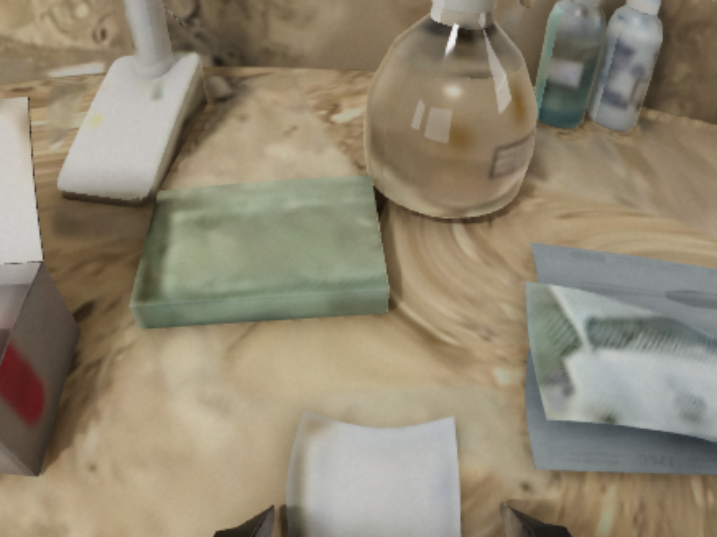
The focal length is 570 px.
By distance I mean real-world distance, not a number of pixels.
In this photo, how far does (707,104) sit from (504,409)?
0.331m

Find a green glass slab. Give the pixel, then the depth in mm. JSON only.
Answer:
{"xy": [329, 230], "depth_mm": 259}

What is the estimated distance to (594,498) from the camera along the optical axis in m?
0.185

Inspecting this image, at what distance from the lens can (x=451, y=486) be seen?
186 millimetres

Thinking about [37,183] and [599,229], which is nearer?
[599,229]

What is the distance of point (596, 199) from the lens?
308 millimetres

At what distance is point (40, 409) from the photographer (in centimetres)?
19.6

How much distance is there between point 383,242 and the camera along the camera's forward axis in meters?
0.279

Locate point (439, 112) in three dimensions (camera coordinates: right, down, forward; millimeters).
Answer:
(36, -70, 243)

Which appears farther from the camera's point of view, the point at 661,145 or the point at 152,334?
the point at 661,145

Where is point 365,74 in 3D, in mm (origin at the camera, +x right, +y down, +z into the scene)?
(5, -146, 409)

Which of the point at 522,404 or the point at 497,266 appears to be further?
the point at 497,266

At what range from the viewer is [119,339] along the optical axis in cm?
23.7

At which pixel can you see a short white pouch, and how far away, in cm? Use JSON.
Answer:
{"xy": [379, 488], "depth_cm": 18.6}

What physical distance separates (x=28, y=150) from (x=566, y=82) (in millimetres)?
304

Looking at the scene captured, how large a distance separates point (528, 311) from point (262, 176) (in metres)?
0.168

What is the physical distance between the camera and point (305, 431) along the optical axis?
0.668ft

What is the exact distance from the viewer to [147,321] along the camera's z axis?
0.235 metres

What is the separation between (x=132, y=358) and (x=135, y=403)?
2.3cm
